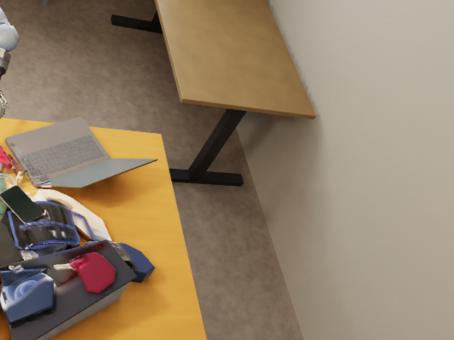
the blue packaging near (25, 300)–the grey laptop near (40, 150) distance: 0.64 metres.
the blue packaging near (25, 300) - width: 0.15 metres.
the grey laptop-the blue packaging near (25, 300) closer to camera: The blue packaging.
